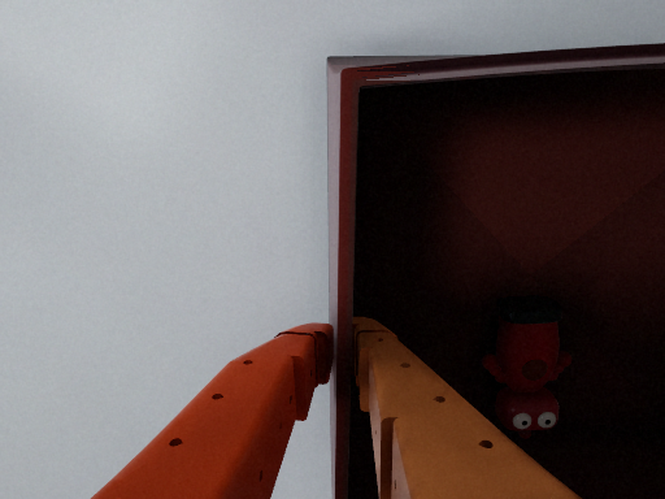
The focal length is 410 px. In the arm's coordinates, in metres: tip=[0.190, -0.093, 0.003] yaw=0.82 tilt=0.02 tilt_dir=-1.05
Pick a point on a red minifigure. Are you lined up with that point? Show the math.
Red minifigure: at (520, 354)
Spot straight below the gripper: (300, 263)
Gap right in the picture: about 0.063 m
Gap up in the picture: about -0.018 m
Picture right, in the arm's axes = (cos(yaw), sin(yaw)) = (cos(0.82), sin(0.82)) = (0.682, 0.731)
Picture up, in the arm's axes = (-sin(yaw), cos(yaw)) = (-0.731, 0.682)
Move = gap right * picture right + gap up * picture up = 0.063 * (0.682, 0.731) + (-0.018) * (-0.731, 0.682) = (0.056, 0.034) m
Goal = tip + move = (0.190, -0.093) + (0.056, 0.034) = (0.246, -0.059) m
Length of the move = sqrt(0.056^2 + 0.034^2) = 0.066 m
Lined up (within 0.02 m)? 0.066 >= 0.02, so no
